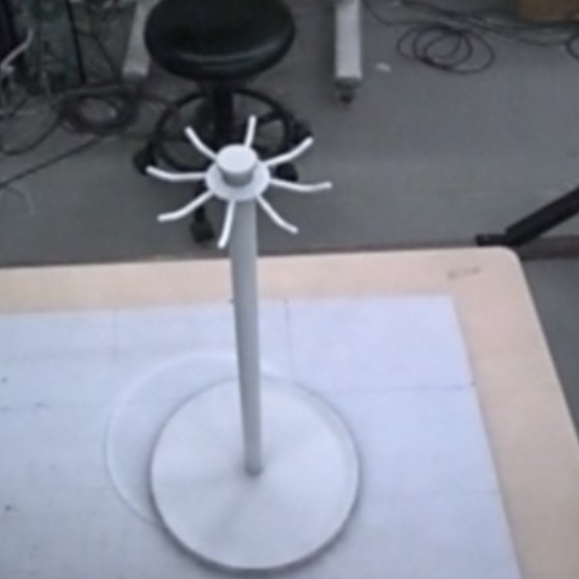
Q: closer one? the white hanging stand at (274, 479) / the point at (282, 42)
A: The white hanging stand at (274, 479)
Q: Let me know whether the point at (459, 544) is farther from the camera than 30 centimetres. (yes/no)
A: Yes
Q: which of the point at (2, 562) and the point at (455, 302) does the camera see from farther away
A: The point at (455, 302)
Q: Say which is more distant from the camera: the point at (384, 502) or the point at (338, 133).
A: The point at (338, 133)
